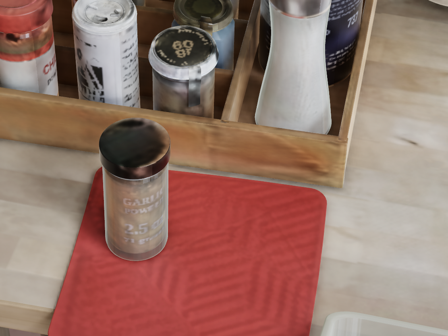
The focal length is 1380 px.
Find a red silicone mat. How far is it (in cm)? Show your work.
Location: (232, 291)
Endpoints: (72, 253), (317, 285)
Span in the image = √((317 − 72)² + (285 − 253)²) = 247 px
Physical span ≈ 18.7 cm
Depth = focal length × physical span / span in the image = 1380 × 18.7 / 247 = 104.5 cm
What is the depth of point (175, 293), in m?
1.021
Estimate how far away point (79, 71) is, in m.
1.090
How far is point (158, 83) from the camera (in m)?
1.078
